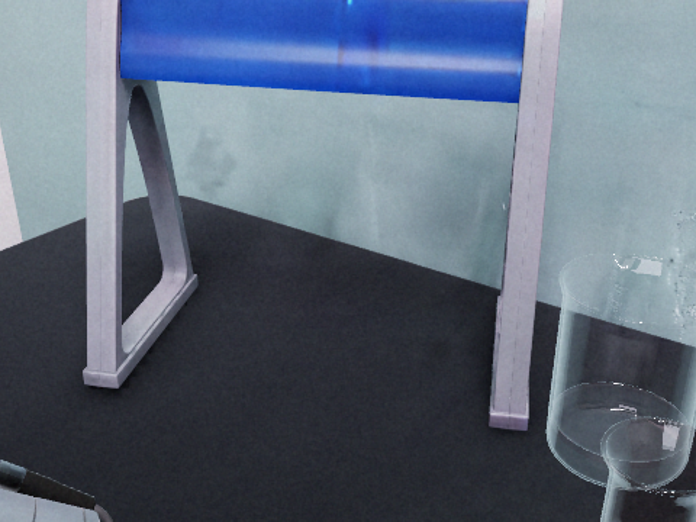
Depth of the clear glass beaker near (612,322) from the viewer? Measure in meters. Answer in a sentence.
The clear glass beaker near (612,322) appears at a camera distance of 0.47 meters.
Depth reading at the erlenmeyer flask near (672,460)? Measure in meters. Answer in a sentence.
Seen from the camera, the erlenmeyer flask near (672,460) lies at a depth of 0.33 meters.
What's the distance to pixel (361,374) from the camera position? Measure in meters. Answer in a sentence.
The distance from the camera to pixel (361,374) comes out to 0.63 meters.
